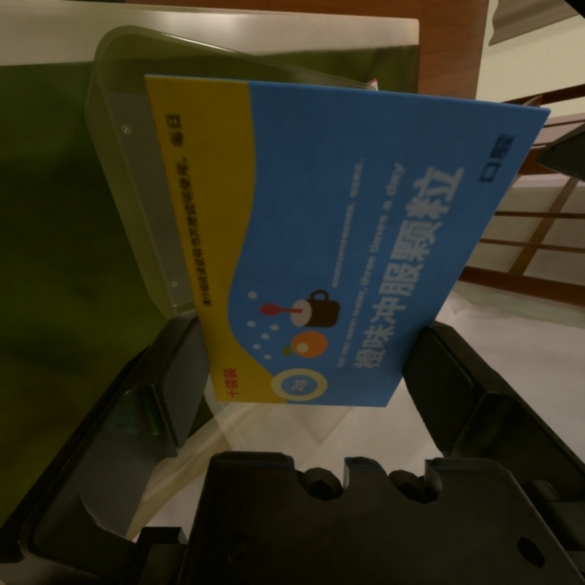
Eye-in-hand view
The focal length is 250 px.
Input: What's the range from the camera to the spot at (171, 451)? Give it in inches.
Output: about 2.6 inches
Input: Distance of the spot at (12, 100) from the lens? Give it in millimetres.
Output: about 144 millimetres
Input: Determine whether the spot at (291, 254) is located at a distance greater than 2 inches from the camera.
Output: yes
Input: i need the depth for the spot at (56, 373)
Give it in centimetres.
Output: about 19.3 centimetres
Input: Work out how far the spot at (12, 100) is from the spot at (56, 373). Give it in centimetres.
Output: about 18.4 centimetres
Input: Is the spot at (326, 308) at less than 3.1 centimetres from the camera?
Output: no
